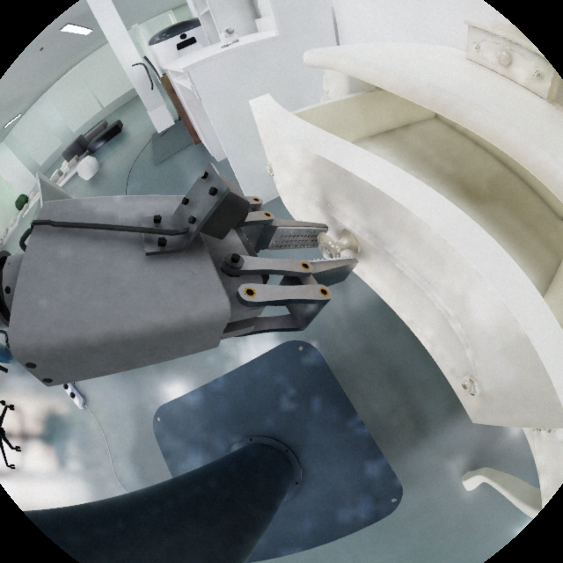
> distance from camera to the surface at (515, 246)?
a. 2.2 inches b. 4.1 inches c. 7.5 inches
c
> What's the depth of the surface at (166, 234) in this frame?
a. 6.9 inches b. 3.8 inches c. 12.4 inches d. 22.3 inches
b
> How far into the scene is the surface at (226, 56), counting from the camera?
a. 65.9 inches b. 20.5 inches c. 36.8 inches
b
> Compute the depth of the surface at (154, 247) in camera coordinates.
a. 1.8 inches b. 2.6 inches c. 3.7 inches d. 5.3 inches
c
> is the camera less than 70 inches away from the surface at (252, 185)
a. Yes b. No
a
> What's the distance between the surface at (166, 234) and the surface at (154, 247)?
0.3 inches
